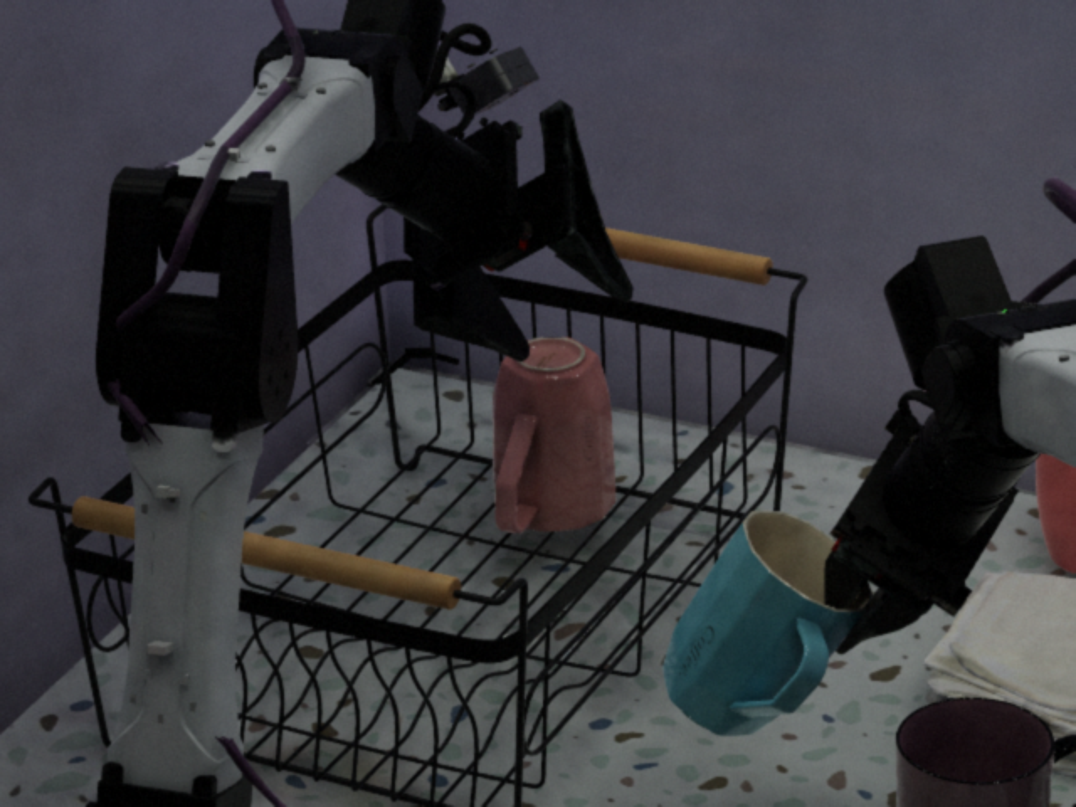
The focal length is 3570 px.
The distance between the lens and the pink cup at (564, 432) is 7.7 ft.
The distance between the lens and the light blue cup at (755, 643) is 6.4 ft.
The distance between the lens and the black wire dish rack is 6.5 ft.
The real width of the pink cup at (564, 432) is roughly 0.3 ft.
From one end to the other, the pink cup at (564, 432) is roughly 0.4 ft.
